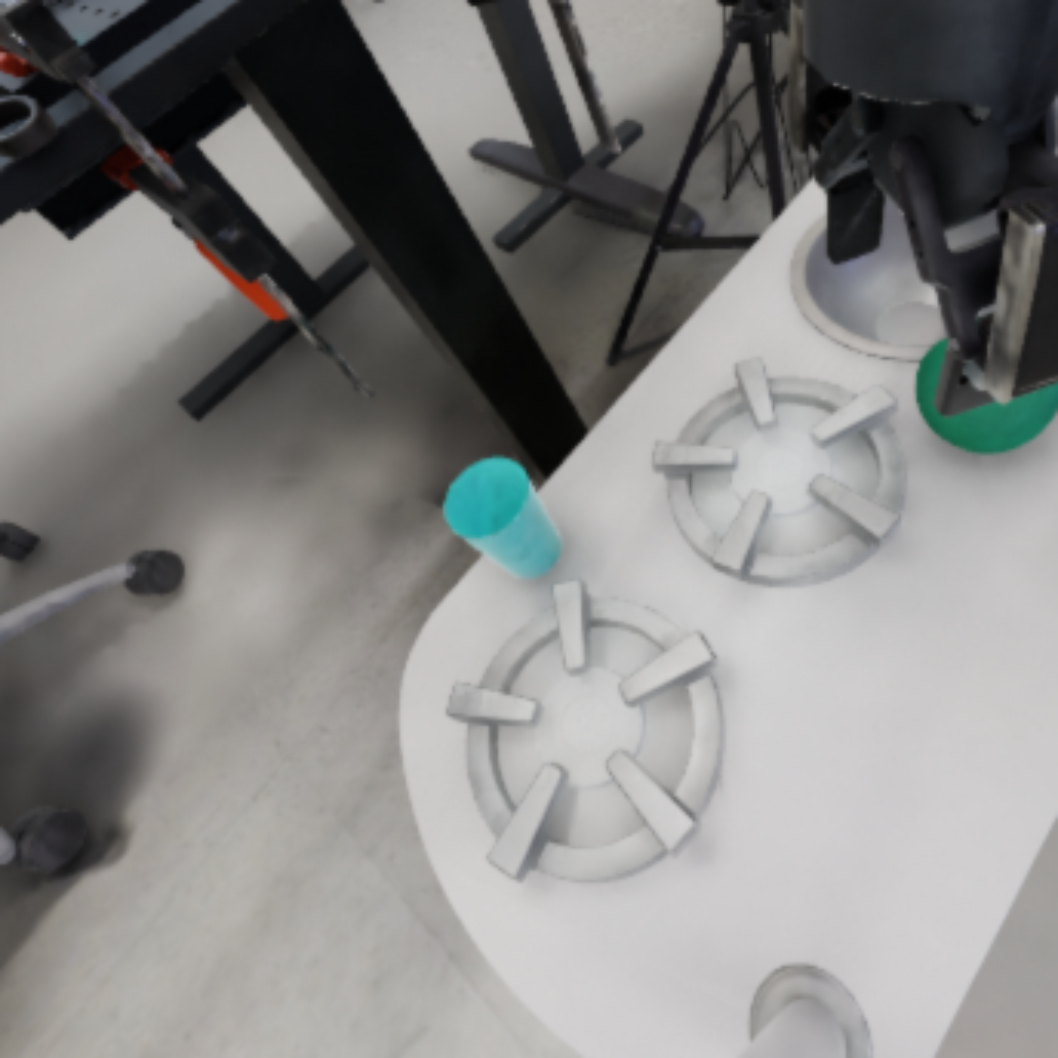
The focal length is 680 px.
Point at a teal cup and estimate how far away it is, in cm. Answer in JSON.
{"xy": [496, 505], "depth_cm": 40.1}
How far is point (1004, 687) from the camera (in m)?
0.305
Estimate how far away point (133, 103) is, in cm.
32.3
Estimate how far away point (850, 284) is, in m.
0.513
